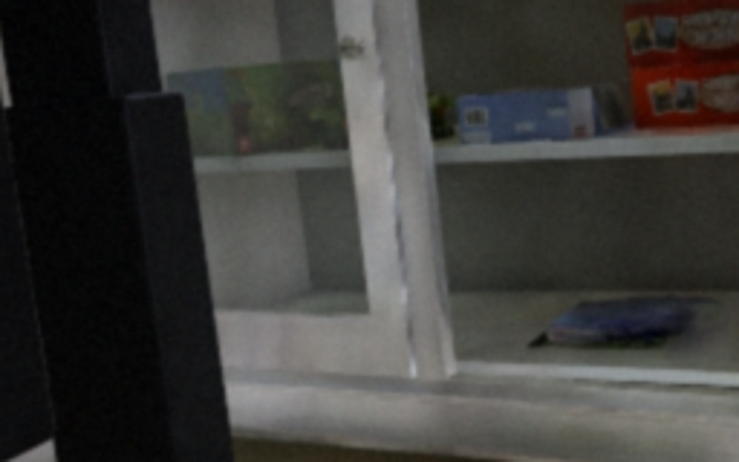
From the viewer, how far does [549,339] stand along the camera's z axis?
150.4 centimetres

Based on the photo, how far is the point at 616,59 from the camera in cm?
170.3

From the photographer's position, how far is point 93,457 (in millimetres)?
878

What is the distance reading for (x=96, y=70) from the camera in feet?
2.71

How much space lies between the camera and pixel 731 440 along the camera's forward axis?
124.2cm

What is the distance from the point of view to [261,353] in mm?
1649

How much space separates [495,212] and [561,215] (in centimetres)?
12.4

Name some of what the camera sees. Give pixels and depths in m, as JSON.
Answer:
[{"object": "blue pouch", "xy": [604, 324], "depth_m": 1.492}, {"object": "red box", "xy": [697, 33], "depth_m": 1.345}, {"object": "blue box", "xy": [512, 119], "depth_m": 1.397}]

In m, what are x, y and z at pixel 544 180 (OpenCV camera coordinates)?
(0.288, -0.083, 1.815)

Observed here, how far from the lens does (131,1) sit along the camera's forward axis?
84.8 cm

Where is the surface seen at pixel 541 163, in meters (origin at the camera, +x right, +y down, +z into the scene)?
(0.283, -0.111, 1.812)

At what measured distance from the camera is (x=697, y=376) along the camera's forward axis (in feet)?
4.26
